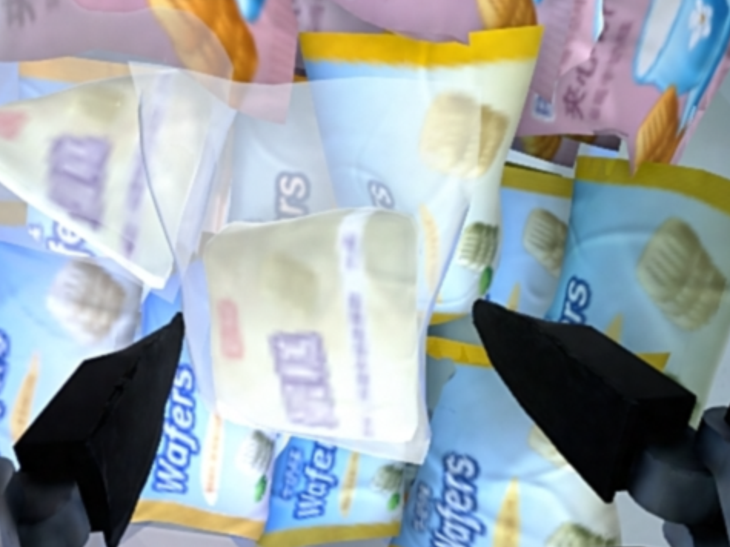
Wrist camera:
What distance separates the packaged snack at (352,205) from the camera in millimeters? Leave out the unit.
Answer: 97
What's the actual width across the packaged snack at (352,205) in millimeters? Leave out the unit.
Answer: 74
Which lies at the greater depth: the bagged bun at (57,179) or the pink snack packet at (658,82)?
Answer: pink snack packet
